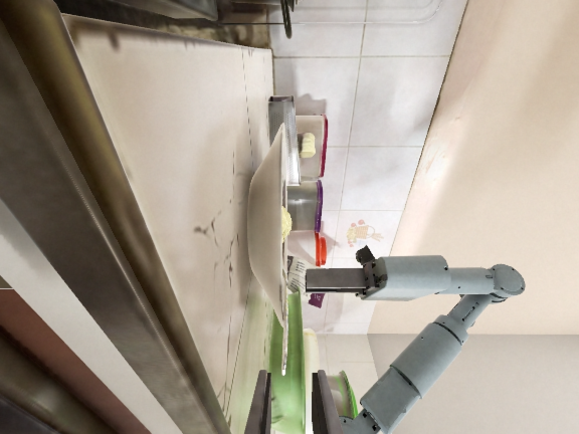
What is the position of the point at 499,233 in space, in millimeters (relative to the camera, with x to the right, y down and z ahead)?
(706, 56, 835)

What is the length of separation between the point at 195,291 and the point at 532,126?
35.17 inches

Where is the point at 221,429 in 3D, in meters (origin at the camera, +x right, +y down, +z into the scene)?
(-0.040, 0.126, 0.145)

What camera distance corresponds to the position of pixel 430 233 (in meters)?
0.836

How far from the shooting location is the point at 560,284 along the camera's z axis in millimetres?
976

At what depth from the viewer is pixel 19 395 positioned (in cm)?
12.7

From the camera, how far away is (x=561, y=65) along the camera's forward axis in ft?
1.855

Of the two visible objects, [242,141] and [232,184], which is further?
[242,141]

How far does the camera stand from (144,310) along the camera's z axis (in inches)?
2.91

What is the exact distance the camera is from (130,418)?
189 mm

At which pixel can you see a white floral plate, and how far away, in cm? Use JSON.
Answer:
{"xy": [264, 205], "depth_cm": 21.0}

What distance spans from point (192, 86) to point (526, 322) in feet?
5.234

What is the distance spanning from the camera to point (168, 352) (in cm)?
8.8

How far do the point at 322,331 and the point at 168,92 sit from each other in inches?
48.44

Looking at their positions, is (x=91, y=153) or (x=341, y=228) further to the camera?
(x=341, y=228)

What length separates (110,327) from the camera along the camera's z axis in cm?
7.8

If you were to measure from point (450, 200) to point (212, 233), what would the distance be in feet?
2.729

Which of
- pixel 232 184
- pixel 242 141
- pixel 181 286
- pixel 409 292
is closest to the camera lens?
pixel 181 286
